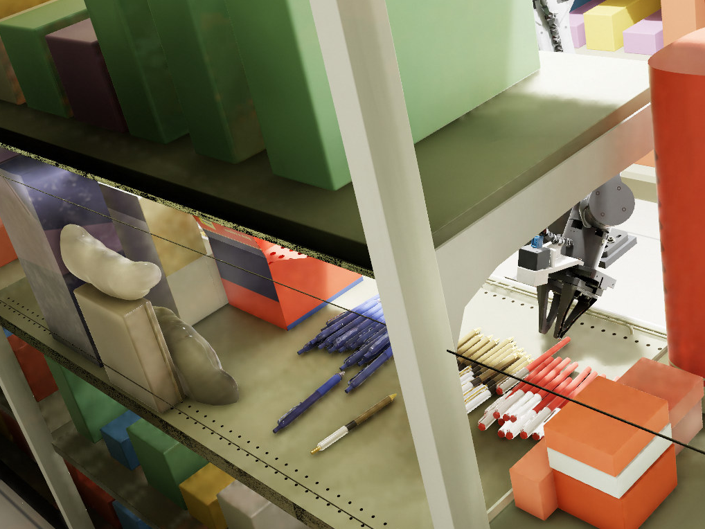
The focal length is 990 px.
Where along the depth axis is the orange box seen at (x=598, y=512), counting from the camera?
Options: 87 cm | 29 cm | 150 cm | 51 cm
87 cm
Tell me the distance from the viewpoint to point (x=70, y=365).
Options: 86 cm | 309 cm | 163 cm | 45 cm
163 cm
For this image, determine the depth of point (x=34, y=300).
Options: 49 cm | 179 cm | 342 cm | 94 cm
179 cm
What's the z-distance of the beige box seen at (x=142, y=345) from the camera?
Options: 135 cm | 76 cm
135 cm
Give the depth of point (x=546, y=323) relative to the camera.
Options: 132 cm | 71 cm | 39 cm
132 cm
